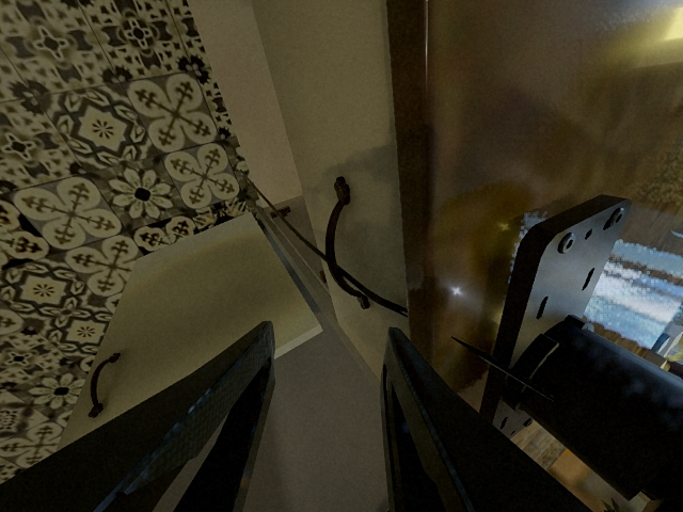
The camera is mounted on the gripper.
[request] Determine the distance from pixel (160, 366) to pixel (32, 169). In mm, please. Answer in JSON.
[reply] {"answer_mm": 771}
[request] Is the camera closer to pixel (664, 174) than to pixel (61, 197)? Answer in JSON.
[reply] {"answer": true}
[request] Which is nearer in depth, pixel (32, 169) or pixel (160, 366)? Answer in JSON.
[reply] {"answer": "pixel (160, 366)"}
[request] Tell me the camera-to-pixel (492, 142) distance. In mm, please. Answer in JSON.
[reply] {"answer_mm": 111}
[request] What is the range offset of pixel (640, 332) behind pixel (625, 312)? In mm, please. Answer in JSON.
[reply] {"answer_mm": 111}
